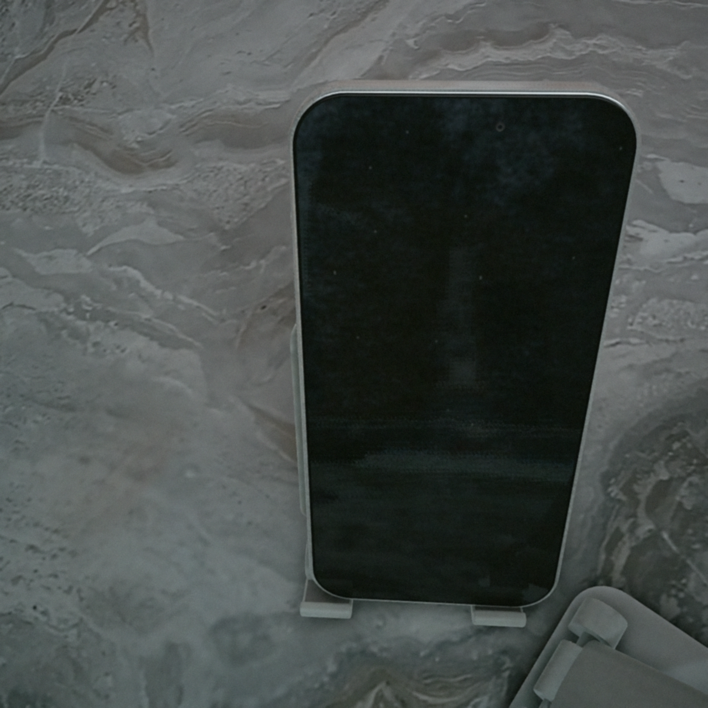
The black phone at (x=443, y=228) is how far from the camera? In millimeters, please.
162 mm.
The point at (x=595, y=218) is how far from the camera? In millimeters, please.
159 mm.
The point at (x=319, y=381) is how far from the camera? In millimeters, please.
185 mm.
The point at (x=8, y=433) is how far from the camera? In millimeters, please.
266 mm.
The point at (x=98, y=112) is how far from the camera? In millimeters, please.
329 mm.
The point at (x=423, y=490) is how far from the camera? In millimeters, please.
200 mm.
